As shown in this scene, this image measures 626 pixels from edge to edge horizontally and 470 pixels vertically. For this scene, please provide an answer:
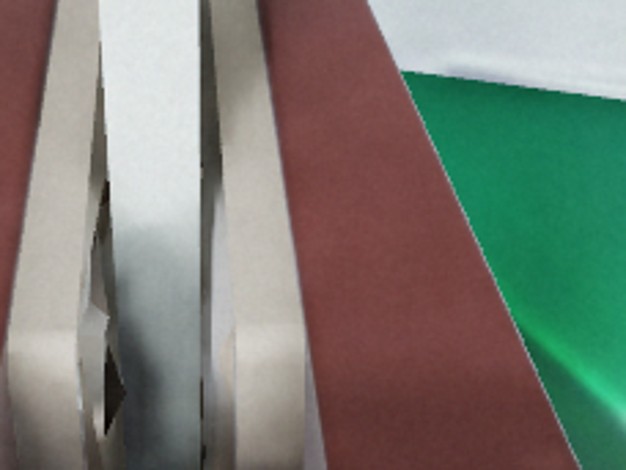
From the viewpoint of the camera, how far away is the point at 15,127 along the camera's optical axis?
1.57 inches

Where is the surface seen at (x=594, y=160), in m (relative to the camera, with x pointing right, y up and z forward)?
(0.053, 0.014, 0.227)

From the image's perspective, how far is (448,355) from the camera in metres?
0.032

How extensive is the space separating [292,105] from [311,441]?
0.014 metres

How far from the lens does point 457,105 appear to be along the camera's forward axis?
0.706ft

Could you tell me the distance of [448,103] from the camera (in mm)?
215

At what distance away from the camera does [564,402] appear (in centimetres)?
26.8

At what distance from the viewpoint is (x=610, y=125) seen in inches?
8.74

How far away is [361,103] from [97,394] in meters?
0.014

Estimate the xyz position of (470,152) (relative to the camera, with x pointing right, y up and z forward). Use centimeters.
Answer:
(2.9, 1.6, 22.2)

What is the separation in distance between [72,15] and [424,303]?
0.022 metres

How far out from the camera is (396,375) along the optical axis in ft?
0.103

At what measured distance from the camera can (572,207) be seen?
0.233 metres

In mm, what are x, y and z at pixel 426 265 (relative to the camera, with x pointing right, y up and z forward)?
(3, -1, 35)

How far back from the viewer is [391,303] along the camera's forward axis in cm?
3.4
